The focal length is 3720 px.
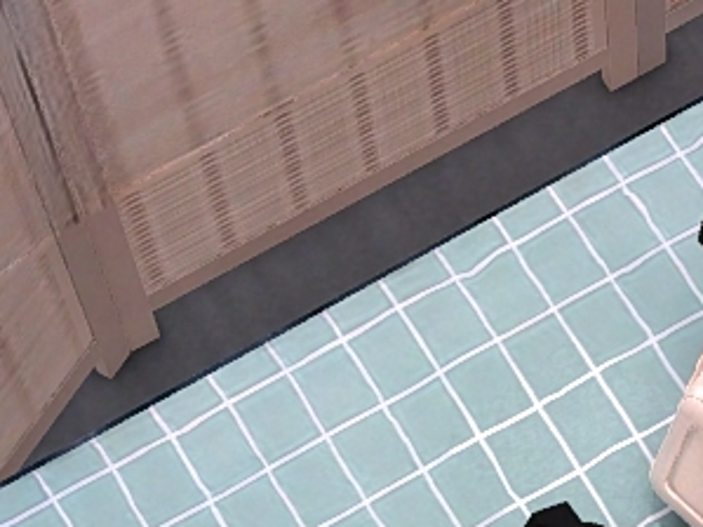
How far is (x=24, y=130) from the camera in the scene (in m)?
2.667

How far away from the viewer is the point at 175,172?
9.383 ft

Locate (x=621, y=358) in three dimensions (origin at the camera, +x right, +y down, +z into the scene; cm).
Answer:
(15.9, 5.6, 218.9)

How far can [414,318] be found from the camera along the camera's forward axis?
2.211 m

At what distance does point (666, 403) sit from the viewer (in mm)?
2175

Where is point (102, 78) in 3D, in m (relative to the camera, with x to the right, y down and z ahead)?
(-0.179, -0.133, 2.689)

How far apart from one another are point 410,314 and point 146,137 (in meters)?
0.622

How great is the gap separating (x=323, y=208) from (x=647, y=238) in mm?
837

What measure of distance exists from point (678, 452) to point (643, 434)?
0.309 feet

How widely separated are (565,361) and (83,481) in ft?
0.957

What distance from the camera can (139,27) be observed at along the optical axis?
265.5 cm

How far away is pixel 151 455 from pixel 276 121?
72.0 cm

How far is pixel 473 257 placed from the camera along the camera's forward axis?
222.4 centimetres

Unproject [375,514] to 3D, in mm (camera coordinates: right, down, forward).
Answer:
(14, 146, 2163)

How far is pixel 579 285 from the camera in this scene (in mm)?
2210

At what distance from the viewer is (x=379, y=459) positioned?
2.177m

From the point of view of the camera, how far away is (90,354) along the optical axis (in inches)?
117.73

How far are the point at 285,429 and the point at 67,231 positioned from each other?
26.41 inches
